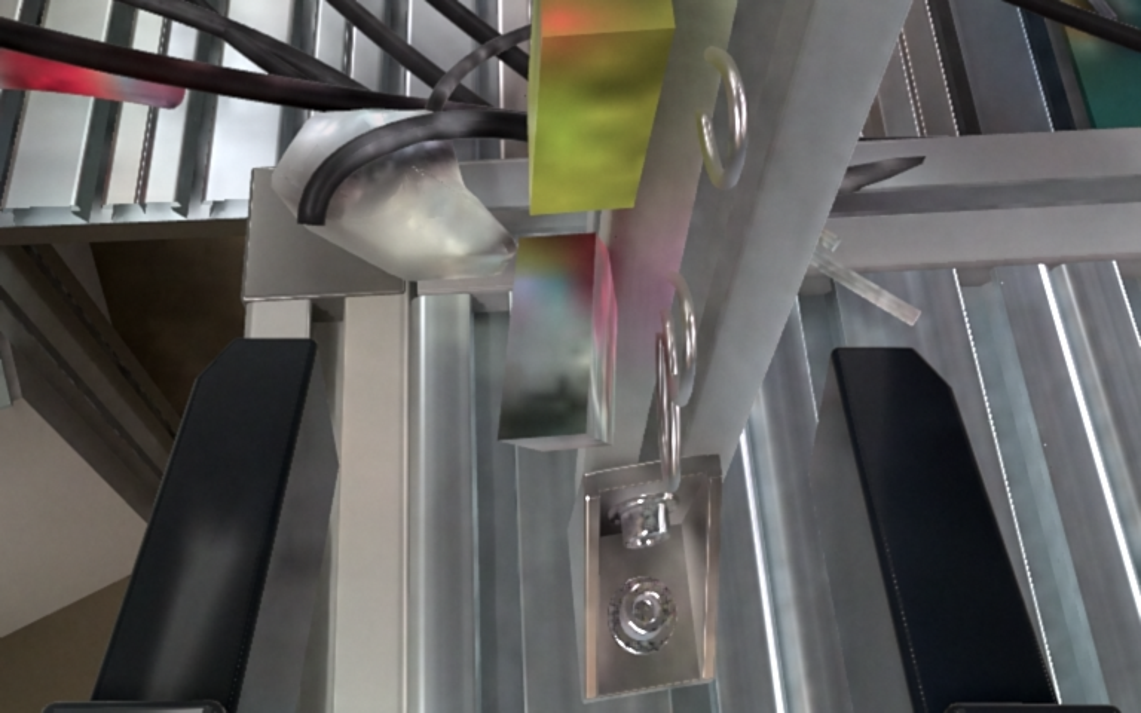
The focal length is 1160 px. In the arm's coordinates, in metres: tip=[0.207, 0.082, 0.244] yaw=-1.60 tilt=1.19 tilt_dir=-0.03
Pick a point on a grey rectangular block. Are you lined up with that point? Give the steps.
Grey rectangular block: at (557, 339)
Going straight down, the gripper lands at: (567, 708)
Gap right in the image ≈ -0.002 m
Gap up in the image ≈ 0.020 m
Image right, in the arm's axes = (cos(yaw), sin(yaw)) = (cos(-1.60), sin(-1.60)) = (-0.029, -1.000)
Image up, in the arm's axes = (-sin(yaw), cos(yaw)) = (1.000, -0.029)
Move = gap right × image right + gap up × image up = -0.002 × (-0.029, -1.000) + 0.020 × (1.000, -0.029) = (0.020, 0.001) m
New position = tip + move = (0.207, 0.082) + (0.020, 0.001) = (0.227, 0.083) m
Length of the move = √(0.020² + 0.001²) = 0.02002 m
Lined up (within 0.02 m)? 0.02002 ≥ 0.02, so no
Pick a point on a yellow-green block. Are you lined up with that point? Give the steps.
Yellow-green block: at (583, 42)
Going straight down, the gripper lands at: (567, 708)
Gap right in the image ≈ 0.001 m
Gap up in the image ≈ 0.026 m
Image right, in the arm's axes = (cos(yaw), sin(yaw)) = (cos(-1.60), sin(-1.60)) = (-0.029, -1.000)
Image up, in the arm's axes = (-sin(yaw), cos(yaw)) = (1.000, -0.029)
Move = gap right × image right + gap up × image up = 0.001 × (-0.029, -1.000) + 0.026 × (1.000, -0.029) = (0.026, -0.002) m
New position = tip + move = (0.207, 0.082) + (0.026, -0.002) = (0.233, 0.080) m
Length of the move = √(0.026² + (-0.002)²) = 0.026 m
Lined up (within 0.02 m)? 0.026 ≥ 0.02, so no
